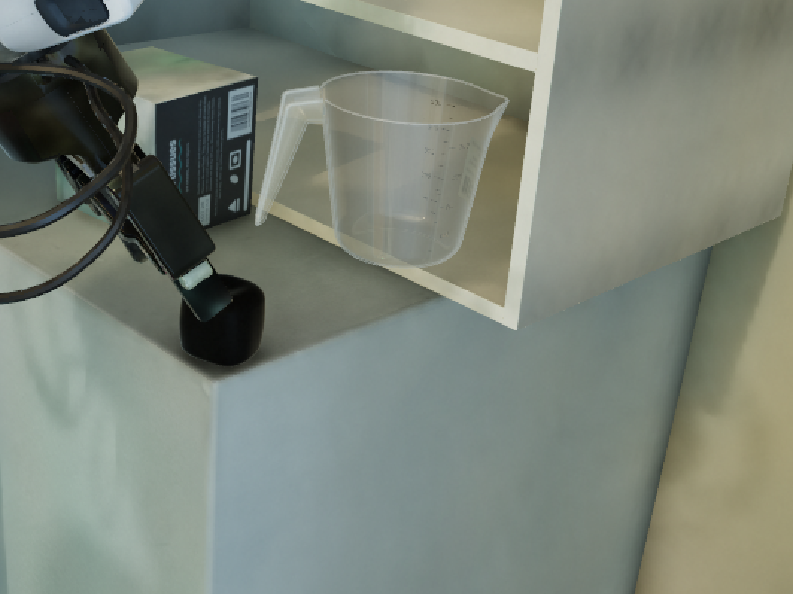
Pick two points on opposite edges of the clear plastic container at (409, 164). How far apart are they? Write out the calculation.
True span: about 15.2 cm
Opposite edges: (276, 125), (475, 191)
Span in the image = sqrt((475 - 276)^2 + (191 - 125)^2) = 210 px
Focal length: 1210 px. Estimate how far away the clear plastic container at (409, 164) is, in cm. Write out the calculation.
Distance from the camera = focal length * true span / span in the image = 1210 * 15.2 / 210 = 87.6 cm
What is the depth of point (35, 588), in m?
1.021
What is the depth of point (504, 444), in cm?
104.1
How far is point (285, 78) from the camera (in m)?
1.352
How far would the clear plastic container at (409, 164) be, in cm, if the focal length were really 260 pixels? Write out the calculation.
Distance from the camera = focal length * true span / span in the image = 260 * 15.2 / 210 = 18.8 cm
